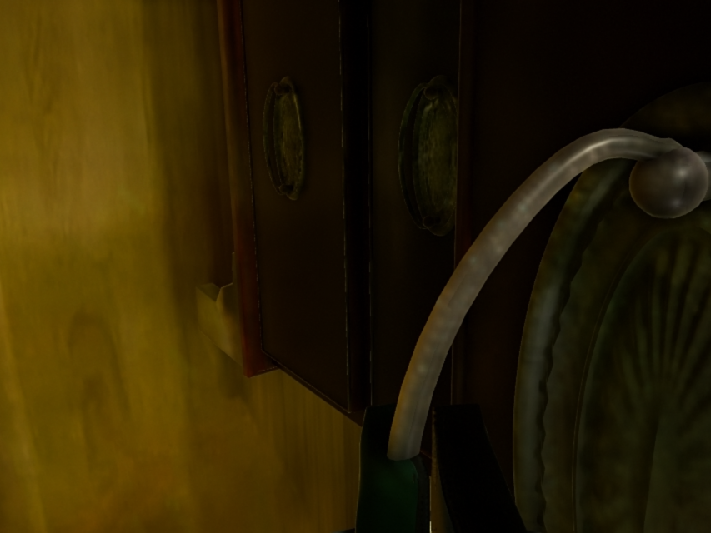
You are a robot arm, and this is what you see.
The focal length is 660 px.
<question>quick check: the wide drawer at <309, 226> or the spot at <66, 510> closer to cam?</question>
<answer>The wide drawer at <309, 226> sits closer.</answer>
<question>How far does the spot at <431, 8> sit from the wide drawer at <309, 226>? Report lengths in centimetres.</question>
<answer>Around 22.0 cm.</answer>
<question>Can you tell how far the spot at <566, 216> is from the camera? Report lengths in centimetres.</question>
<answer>Maybe 9.4 cm.</answer>
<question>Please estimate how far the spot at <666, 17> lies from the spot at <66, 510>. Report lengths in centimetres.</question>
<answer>Best guess: 88.7 cm.</answer>
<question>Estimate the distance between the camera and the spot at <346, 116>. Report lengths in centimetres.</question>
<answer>The camera is 49.9 cm from the spot at <346, 116>.</answer>
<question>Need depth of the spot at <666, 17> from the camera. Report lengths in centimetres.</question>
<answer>Around 8.0 cm.</answer>
